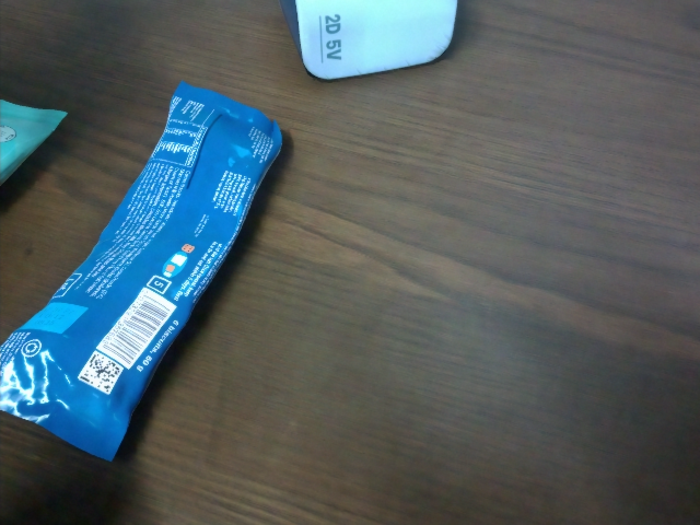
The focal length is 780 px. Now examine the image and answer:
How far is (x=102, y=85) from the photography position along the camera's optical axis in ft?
1.450

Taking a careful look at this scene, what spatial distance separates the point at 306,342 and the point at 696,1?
352 millimetres

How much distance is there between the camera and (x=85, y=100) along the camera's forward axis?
0.434m

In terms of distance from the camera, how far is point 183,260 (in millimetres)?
334

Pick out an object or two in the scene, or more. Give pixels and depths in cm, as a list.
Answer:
- blue packet (185, 225): 35.1 cm

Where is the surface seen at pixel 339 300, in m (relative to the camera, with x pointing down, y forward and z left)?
(0.017, 0.349, 0.005)

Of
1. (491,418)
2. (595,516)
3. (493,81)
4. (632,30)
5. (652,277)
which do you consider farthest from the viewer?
(632,30)

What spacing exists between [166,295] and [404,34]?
8.18 inches

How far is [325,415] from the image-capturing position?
0.313 m

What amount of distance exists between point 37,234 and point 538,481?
0.252 m

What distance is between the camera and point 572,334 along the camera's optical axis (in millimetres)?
338

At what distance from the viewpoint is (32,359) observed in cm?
29.1

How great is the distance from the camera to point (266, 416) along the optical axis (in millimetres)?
313

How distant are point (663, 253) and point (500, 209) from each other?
0.257ft

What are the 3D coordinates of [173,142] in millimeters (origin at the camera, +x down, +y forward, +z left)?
(-57, 371, 84)

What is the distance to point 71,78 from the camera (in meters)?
0.446

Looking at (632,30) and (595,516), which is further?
(632,30)

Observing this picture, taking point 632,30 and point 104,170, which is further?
point 632,30
